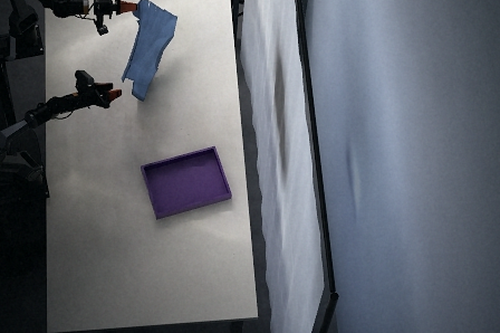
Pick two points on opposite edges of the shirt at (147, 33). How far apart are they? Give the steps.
Physical span ≈ 27.9 cm
Edges: (127, 78), (160, 8)
Span in pixels = √((160 - 127)² + (78 - 8)²) = 77 px
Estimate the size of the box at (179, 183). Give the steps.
Physical span ≈ 28.2 cm
Edges: (148, 192), (224, 171)
Span in pixels = √((224 - 148)² + (192 - 171)²) = 79 px
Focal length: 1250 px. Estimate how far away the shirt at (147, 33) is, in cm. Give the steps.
Distance from the camera = focal length × physical span / span in pixels = 1250 × 27.9 / 77 = 452.9 cm
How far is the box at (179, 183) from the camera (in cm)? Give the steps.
Distance from the camera = focal length × physical span / span in pixels = 1250 × 28.2 / 79 = 446.2 cm
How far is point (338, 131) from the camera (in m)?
4.782
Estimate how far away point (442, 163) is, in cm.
308.5
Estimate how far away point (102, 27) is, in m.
4.161
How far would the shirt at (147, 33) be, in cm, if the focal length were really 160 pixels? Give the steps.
Distance from the camera = focal length × physical span / span in pixels = 160 × 27.9 / 77 = 58.0 cm
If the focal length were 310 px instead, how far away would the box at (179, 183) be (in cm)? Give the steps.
Distance from the camera = focal length × physical span / span in pixels = 310 × 28.2 / 79 = 110.7 cm
